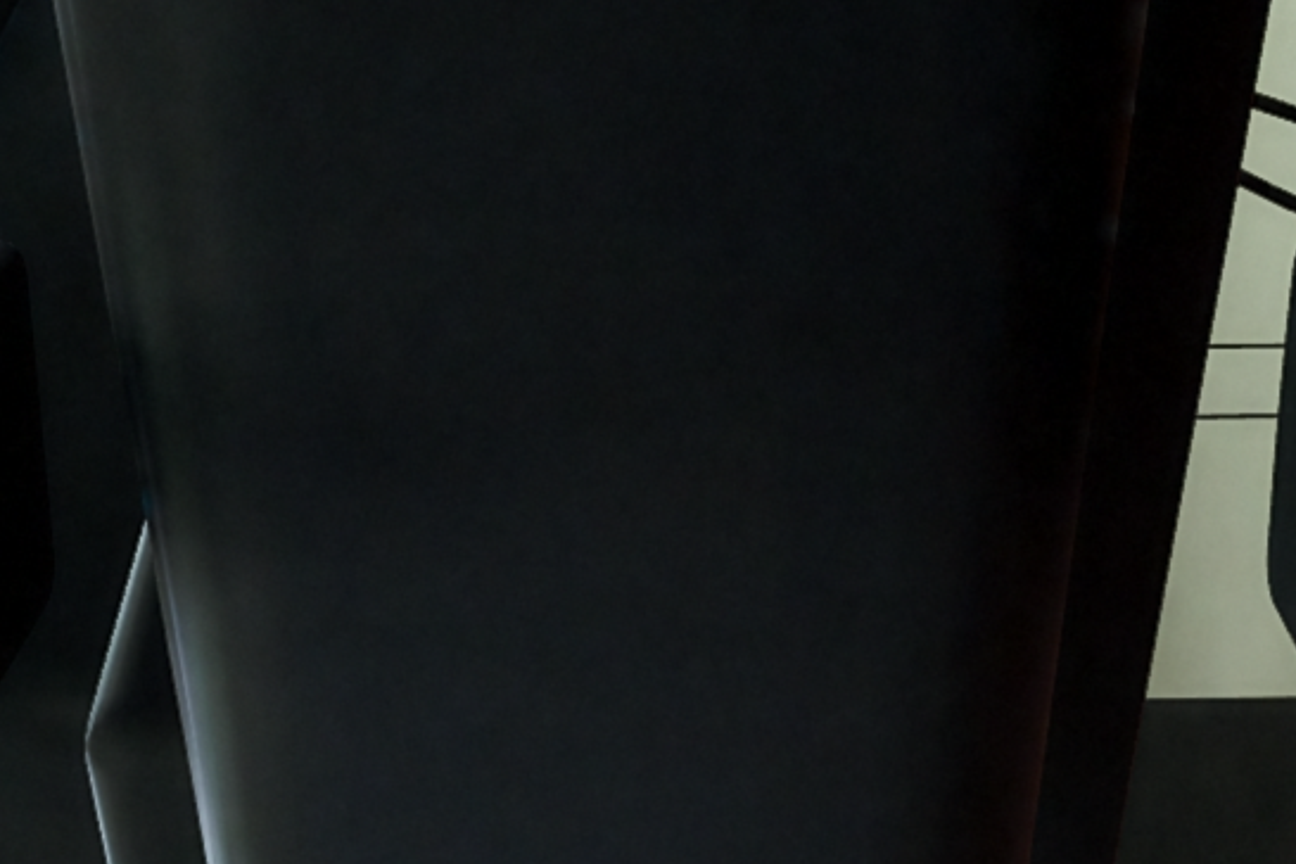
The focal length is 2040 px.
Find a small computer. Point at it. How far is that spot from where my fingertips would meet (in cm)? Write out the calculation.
Where the fingertips would meet: pixel (657, 368), depth ≈ 11.9 cm
Small computer: pixel (670, 404), depth ≈ 9.7 cm
Ahead = object depth - fingertip depth = 9.7 - 11.9 = -2.2 cm
Right of the fingertips ≈ 0.1 cm
Down from the fingertips ≈ 0.0 cm
Straight-line distance = √(ahead² + right² + down²) = √((-2.2)² + 0.1² + 0.0²) = 2.2 cm
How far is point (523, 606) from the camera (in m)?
0.103
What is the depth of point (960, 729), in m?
0.109
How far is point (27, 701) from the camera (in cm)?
24.3
